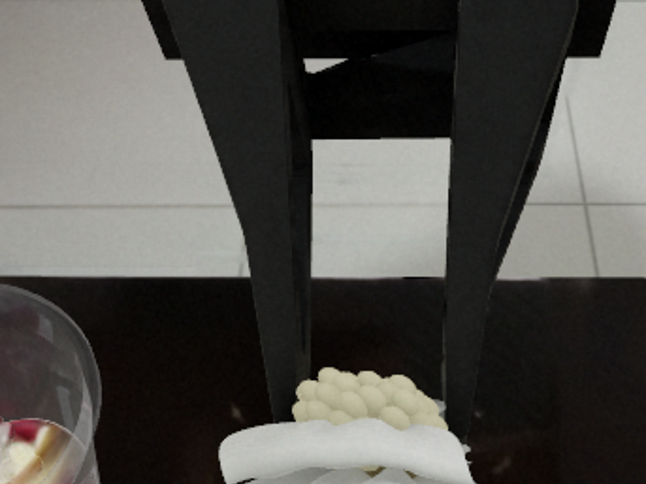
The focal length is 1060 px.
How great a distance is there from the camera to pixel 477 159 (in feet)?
0.569

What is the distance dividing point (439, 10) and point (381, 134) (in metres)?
0.051

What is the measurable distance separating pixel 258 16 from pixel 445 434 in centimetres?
7.4

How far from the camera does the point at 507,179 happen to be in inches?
6.80

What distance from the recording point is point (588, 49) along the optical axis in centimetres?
23.8

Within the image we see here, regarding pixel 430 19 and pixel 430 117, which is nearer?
pixel 430 19

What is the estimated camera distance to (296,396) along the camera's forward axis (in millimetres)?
174

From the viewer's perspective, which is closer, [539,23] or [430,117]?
[539,23]

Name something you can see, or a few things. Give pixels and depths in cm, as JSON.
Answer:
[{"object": "white pearl trimmed bow", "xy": [349, 452], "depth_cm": 14.4}]

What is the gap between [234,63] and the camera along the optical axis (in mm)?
174

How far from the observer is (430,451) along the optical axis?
0.145 m

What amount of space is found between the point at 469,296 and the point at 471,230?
1.1cm

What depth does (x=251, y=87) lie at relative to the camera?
0.174 m

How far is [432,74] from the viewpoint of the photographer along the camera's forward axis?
220 millimetres

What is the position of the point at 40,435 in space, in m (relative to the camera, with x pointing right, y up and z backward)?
(-0.075, -0.051, -0.291)

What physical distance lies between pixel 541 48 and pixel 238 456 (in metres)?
0.082

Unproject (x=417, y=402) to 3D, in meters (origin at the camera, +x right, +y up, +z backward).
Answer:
(0.014, -0.024, -0.162)
